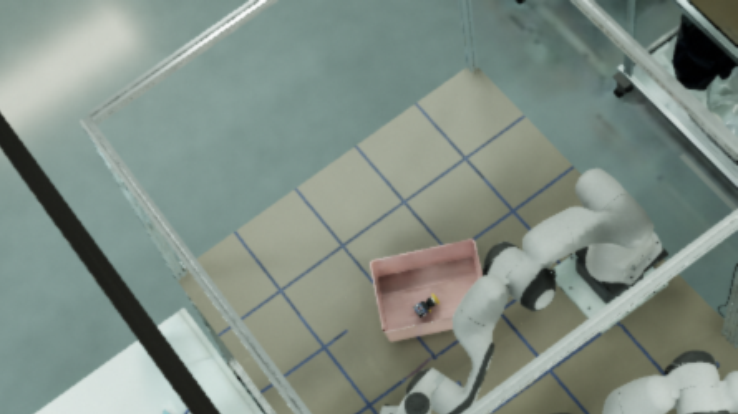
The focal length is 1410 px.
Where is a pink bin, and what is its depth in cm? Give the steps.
Location: (448, 275)
Endpoints: (421, 250), (438, 332)
Size in the image = sqrt((438 - 421)^2 + (332 - 250)^2) = 84 px
Actual size ≈ 25.7 cm
Distance = focal length * actual size / size in the image = 1410 * 25.7 / 84 = 431.4 cm
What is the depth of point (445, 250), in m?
4.226
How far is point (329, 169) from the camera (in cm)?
448.6
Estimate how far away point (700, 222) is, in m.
5.100
